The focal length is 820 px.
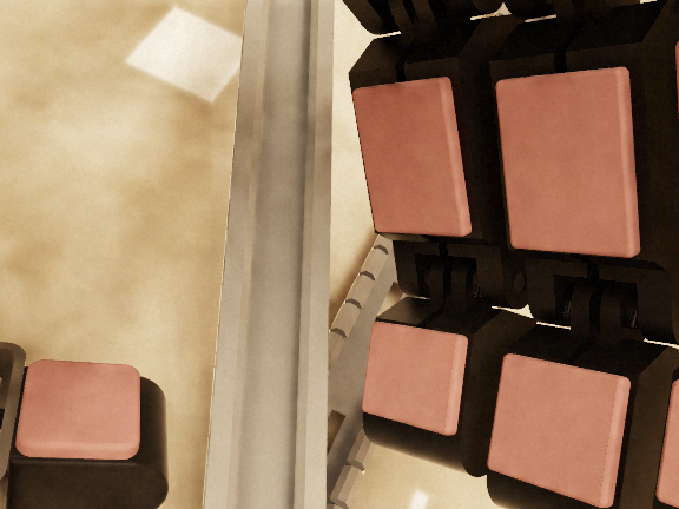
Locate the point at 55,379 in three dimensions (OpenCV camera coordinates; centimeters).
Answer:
(-5.2, 2.3, 15.0)

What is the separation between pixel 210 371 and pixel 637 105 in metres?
0.15

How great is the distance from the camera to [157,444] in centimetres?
15.0

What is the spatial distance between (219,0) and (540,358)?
239mm

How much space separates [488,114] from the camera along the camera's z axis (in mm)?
149

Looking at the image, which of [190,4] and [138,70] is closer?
[138,70]

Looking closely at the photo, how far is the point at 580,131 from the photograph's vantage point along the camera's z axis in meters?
0.13

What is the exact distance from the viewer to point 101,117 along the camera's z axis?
0.28m

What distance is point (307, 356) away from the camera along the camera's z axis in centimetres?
17.3

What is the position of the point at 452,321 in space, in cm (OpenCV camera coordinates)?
(2.2, 1.3, 15.9)

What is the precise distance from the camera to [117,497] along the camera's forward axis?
0.15m

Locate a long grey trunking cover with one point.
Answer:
(290,121)

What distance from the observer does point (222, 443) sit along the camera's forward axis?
16.1 centimetres

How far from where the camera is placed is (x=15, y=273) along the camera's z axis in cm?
24.5

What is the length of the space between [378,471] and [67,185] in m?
0.14

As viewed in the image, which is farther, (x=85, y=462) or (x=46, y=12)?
(x=46, y=12)

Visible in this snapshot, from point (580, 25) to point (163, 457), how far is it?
4.12 inches
